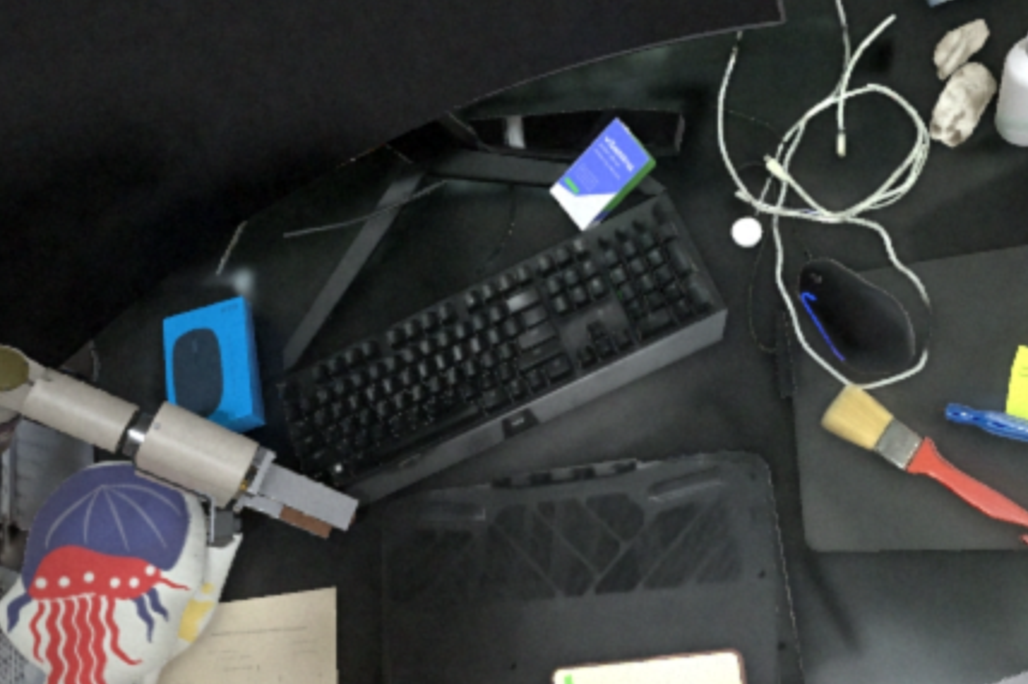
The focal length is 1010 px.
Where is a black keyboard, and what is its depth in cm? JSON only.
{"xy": [584, 332], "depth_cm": 96.0}
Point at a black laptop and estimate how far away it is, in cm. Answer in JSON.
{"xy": [493, 639], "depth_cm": 86.3}
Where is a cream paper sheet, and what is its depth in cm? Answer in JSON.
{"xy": [282, 656], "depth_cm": 93.5}
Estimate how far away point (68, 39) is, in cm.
76.8
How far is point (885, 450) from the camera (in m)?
0.84
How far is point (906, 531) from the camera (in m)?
0.82
